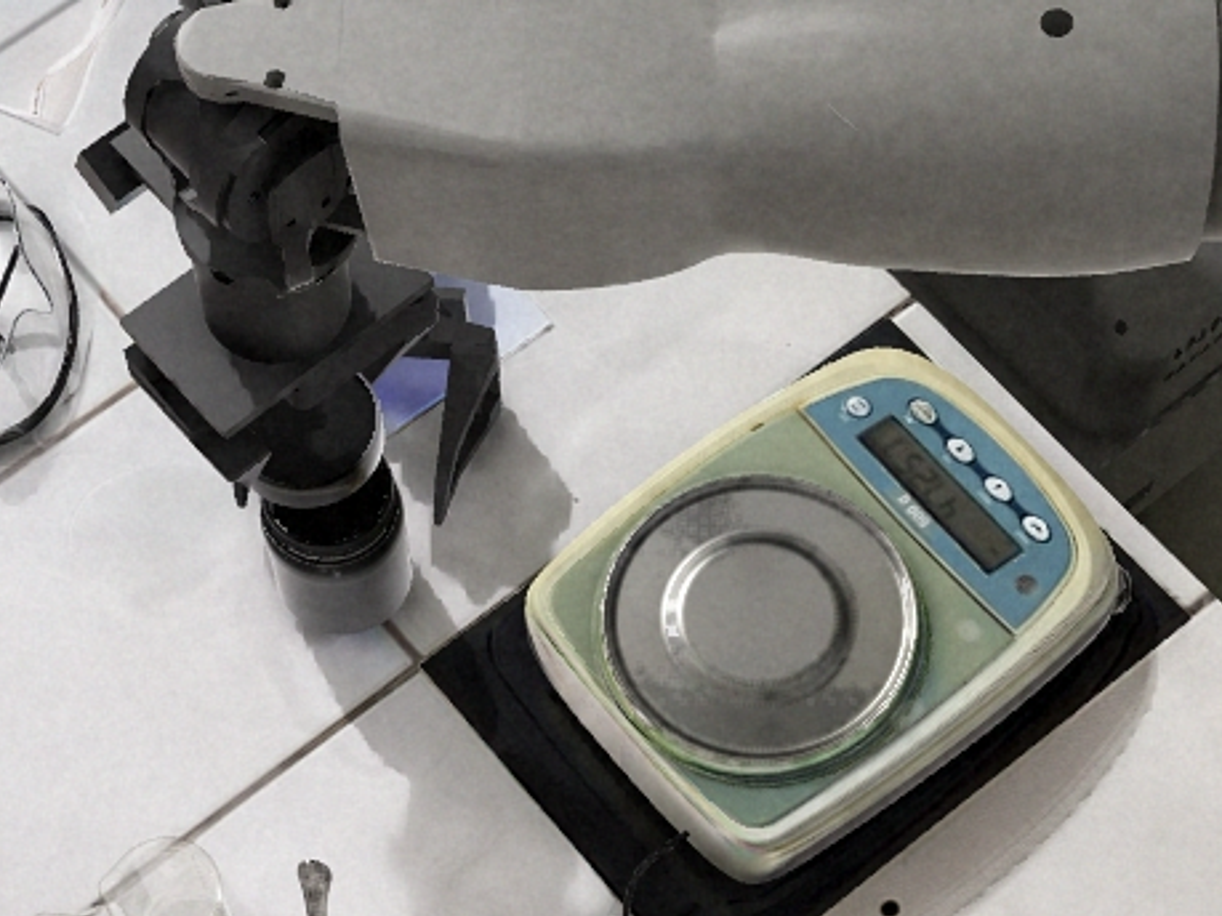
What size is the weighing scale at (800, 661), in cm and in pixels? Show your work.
Physical size ~ 13.6 cm
Edges: (602, 620), (917, 620)
Size in pixels = 917 - 602 = 315 px
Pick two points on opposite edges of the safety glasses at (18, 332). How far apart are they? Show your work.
Physical size ~ 12.1 cm
Edges: (12, 441), (26, 202)
Size in pixels = sqrt((26 - 12)**2 + (441 - 202)**2) = 239 px
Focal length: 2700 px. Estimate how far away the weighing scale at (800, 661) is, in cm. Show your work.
Depth = focal length * physical size / size in pixels = 2700 * 13.6 / 315 = 116.6 cm
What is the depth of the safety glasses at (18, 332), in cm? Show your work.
Depth = focal length * physical size / size in pixels = 2700 * 12.1 / 239 = 136.7 cm
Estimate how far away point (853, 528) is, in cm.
118.9
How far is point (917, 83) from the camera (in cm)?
84.3
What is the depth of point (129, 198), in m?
1.06
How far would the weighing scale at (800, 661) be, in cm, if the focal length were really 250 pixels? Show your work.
Depth = focal length * physical size / size in pixels = 250 * 13.6 / 315 = 10.8 cm
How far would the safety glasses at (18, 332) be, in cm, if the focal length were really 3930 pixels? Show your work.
Depth = focal length * physical size / size in pixels = 3930 * 12.1 / 239 = 199.0 cm
